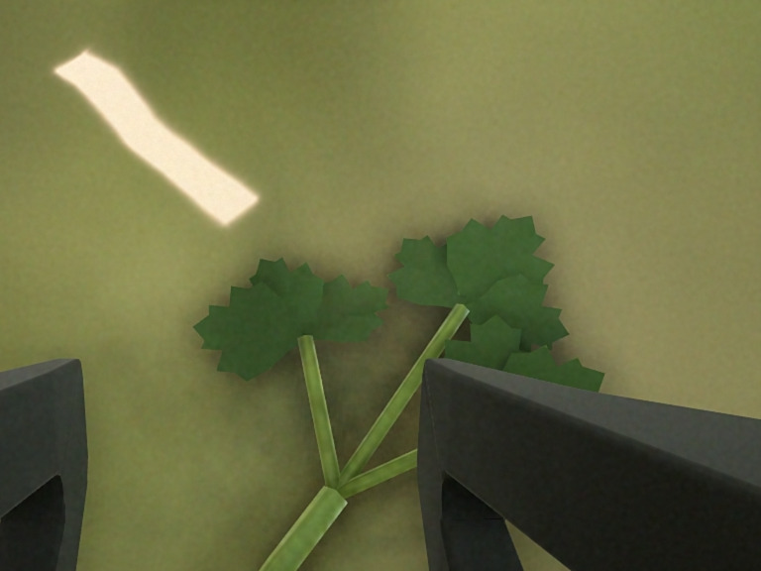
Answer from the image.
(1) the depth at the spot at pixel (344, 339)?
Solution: Around 14.8 centimetres
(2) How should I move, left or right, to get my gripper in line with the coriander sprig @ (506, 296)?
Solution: Right
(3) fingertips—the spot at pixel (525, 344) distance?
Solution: Around 4.7 centimetres
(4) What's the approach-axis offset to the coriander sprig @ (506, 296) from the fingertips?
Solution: Around 3.4 centimetres
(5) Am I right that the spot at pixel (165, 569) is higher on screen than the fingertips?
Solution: No
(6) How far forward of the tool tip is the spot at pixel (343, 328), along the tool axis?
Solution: Around 3.0 centimetres
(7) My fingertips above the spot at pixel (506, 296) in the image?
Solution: No
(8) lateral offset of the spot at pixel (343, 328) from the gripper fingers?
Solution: Right 1.2 centimetres
